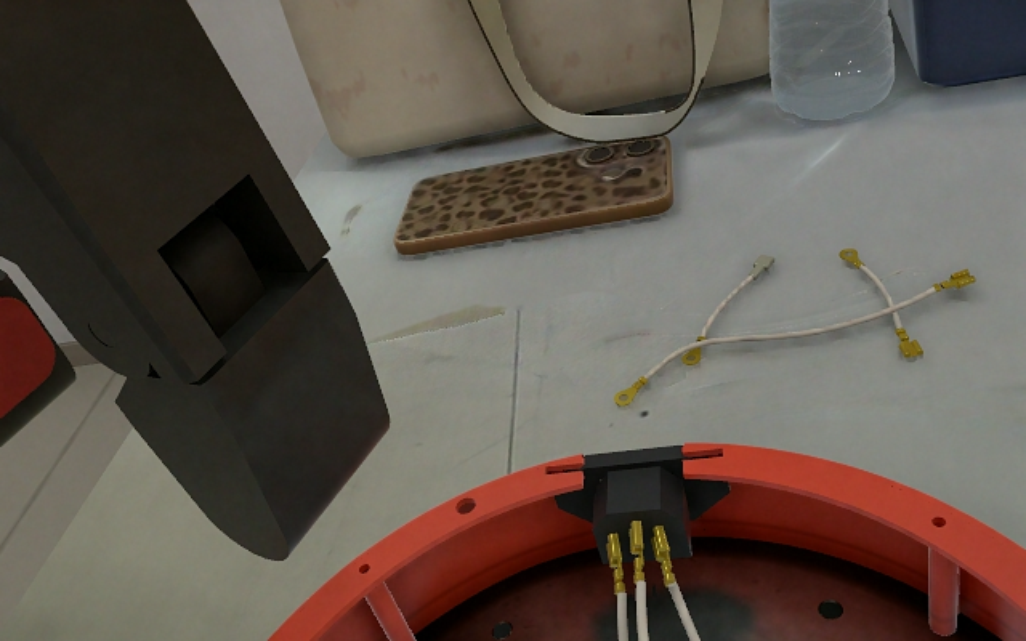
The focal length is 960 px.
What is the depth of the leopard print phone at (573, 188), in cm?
52.3
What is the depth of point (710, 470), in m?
0.25
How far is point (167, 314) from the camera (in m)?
0.16
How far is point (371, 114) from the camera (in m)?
0.60
